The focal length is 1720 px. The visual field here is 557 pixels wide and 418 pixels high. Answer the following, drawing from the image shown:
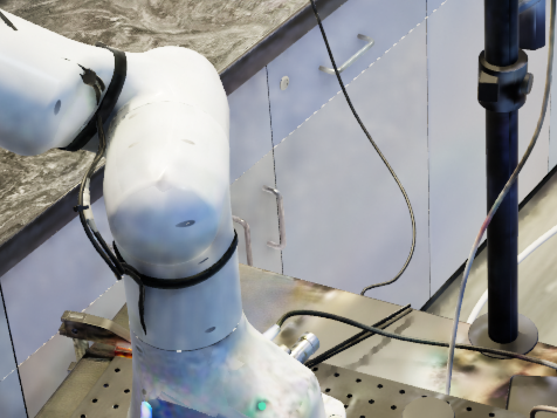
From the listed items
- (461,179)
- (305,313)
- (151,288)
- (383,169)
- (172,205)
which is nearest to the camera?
(172,205)

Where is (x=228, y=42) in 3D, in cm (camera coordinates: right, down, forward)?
(-6.7, -22.5, 233.6)

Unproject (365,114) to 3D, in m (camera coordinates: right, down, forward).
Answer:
(0.135, -0.147, 2.672)

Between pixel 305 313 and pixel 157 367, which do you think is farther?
pixel 305 313

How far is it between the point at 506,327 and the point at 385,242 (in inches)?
38.31

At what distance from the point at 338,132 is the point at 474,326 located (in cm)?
73.2

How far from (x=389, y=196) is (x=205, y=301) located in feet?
4.099

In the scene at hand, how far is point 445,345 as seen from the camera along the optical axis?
6.182 feet

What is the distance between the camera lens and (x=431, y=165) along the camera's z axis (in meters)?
2.923

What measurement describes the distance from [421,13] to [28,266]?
904 mm

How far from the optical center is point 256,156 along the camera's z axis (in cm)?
244.5

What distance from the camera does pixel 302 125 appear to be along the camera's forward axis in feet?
8.280

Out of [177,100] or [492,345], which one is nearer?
[177,100]

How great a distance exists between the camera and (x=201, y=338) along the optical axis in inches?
64.36

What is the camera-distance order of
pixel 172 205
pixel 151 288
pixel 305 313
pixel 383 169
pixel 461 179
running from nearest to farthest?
pixel 172 205, pixel 151 288, pixel 305 313, pixel 383 169, pixel 461 179

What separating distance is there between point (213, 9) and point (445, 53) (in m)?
0.562

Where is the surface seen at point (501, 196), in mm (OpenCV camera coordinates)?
(228, -13, 1757)

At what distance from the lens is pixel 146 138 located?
1491mm

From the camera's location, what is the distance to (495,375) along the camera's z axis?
74.12 inches

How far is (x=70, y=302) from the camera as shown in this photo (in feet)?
7.172

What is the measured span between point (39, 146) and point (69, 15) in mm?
937

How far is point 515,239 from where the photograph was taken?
183.5cm
